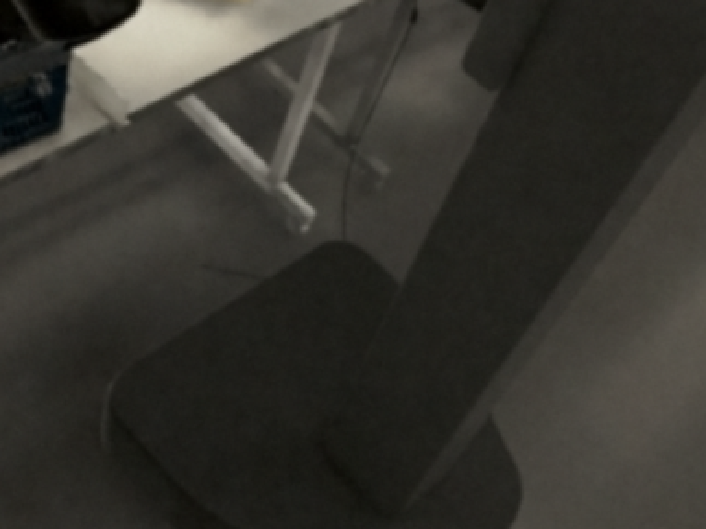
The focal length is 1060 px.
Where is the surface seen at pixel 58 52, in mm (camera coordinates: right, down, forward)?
(-335, -241, 1197)

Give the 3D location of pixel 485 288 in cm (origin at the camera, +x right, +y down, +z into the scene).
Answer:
(15.2, 2.7, 122.0)

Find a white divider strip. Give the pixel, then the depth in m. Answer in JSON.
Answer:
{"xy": [94, 91], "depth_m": 1.351}

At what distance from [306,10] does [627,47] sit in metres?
0.738

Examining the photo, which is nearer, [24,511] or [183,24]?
[183,24]

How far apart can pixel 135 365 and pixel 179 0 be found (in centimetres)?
56.5

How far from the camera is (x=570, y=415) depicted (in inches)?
88.25

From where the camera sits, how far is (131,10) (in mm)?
689

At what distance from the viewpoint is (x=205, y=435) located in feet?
5.302

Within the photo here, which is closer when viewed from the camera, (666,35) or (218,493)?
(666,35)

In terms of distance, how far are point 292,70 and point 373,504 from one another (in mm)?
1326

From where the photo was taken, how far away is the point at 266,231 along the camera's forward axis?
7.542 ft

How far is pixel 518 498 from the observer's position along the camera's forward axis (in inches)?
66.92

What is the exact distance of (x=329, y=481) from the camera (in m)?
1.624

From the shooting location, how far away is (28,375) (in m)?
1.934

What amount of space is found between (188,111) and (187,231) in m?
0.294

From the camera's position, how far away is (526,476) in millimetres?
2120

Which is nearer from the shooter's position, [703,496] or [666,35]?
[666,35]
